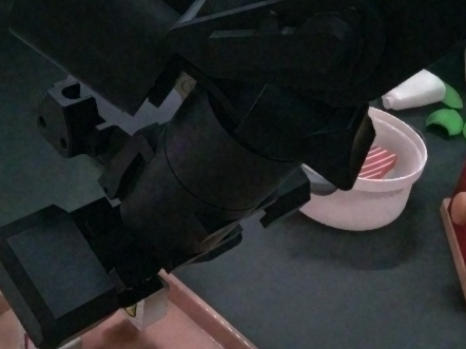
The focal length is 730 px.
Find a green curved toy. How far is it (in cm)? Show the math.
Position in the image: (452, 122)
Opposite edges: (431, 114), (462, 127)
Apparent size = √((462 − 431)² + (127 − 114)²) = 34 px
Real size ≈ 3.3 cm
Depth = focal length × real size / apparent size = 730 × 3.3 / 34 = 70.9 cm
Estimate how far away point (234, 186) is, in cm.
30.5
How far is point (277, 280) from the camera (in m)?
0.53
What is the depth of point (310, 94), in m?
0.27
